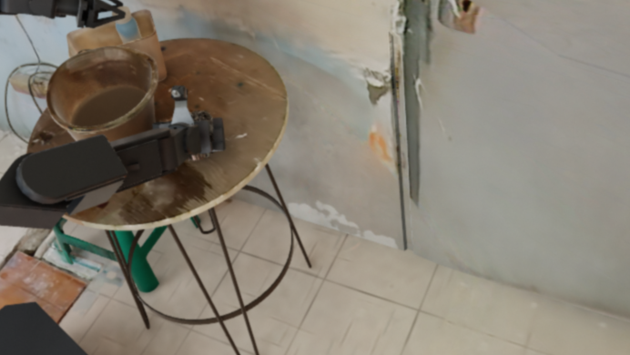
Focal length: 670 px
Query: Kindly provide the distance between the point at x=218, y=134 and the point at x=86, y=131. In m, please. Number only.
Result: 0.26
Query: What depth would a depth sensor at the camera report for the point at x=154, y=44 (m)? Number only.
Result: 1.53
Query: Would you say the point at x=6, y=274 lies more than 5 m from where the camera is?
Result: No.
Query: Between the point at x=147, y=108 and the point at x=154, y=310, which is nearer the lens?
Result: point at x=147, y=108
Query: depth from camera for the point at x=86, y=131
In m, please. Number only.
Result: 1.29
